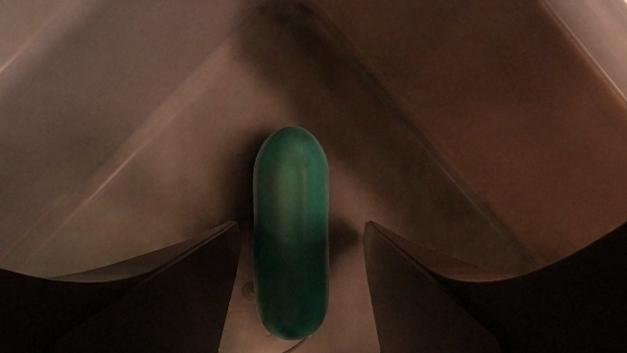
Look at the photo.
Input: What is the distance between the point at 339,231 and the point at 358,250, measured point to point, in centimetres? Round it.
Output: 1 centimetre
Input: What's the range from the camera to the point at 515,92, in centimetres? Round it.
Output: 9 centimetres
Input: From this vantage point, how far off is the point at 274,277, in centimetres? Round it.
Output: 12 centimetres
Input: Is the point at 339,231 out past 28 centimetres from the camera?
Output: no
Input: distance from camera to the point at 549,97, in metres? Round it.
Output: 0.08 metres
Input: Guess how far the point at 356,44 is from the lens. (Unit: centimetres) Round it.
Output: 13 centimetres
